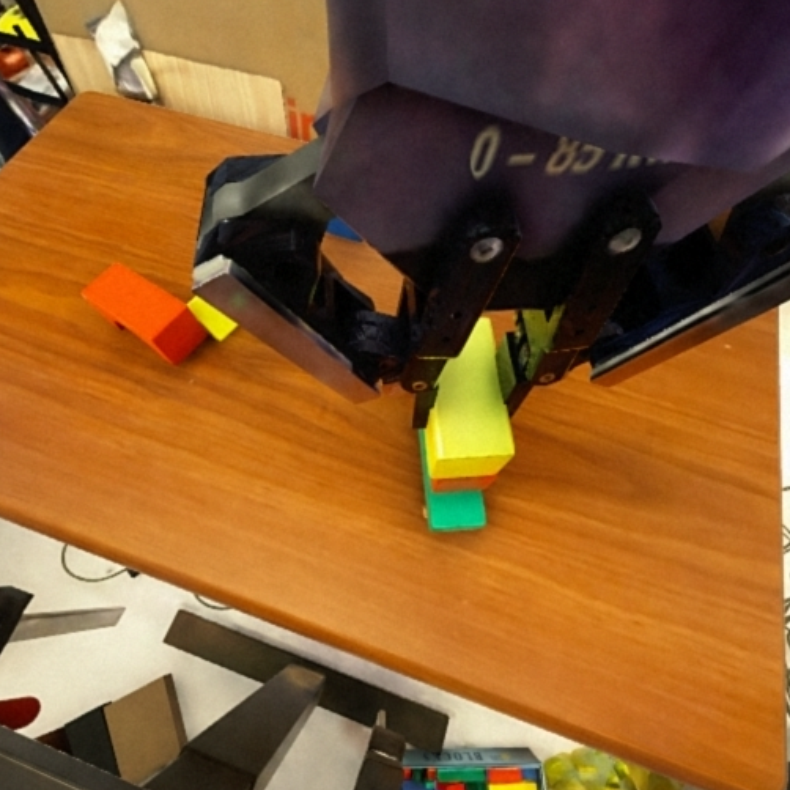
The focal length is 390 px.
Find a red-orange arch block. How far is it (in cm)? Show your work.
Position in the image: (120, 296)
Opposite edges: (132, 331), (160, 289)
Apparent span = sqrt((160 - 132)^2 + (331 - 289)^2) = 50 px
True span ≈ 3.1 cm
Distance from the camera = focal length * true span / apparent span = 390 * 3.1 / 50 = 24.2 cm
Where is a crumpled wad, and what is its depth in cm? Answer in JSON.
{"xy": [115, 40], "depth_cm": 32.8}
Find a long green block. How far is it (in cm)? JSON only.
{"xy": [441, 512], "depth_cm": 20.3}
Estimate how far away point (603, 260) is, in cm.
7.5
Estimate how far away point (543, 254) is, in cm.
8.0
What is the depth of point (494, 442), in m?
0.141
